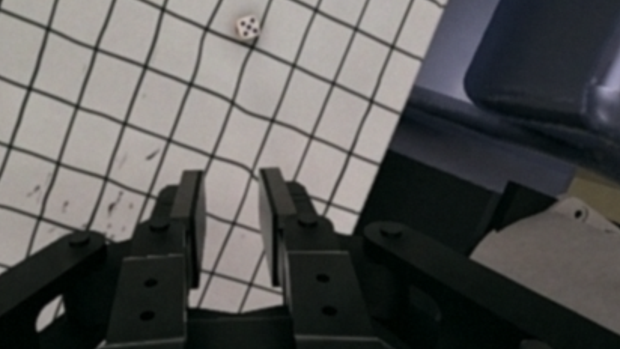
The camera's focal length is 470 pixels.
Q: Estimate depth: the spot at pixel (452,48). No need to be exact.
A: I'd estimate 62 centimetres.
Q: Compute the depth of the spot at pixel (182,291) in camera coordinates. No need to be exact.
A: That's 8 centimetres.
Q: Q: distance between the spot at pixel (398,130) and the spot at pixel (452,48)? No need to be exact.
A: Around 24 centimetres, point to point.
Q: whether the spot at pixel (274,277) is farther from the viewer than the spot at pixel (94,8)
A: No.
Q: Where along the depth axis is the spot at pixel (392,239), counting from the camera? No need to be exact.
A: Depth: 11 centimetres.
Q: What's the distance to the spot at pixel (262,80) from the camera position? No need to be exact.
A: Looks like 37 centimetres.
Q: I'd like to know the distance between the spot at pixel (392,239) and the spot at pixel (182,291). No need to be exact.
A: Approximately 5 centimetres.
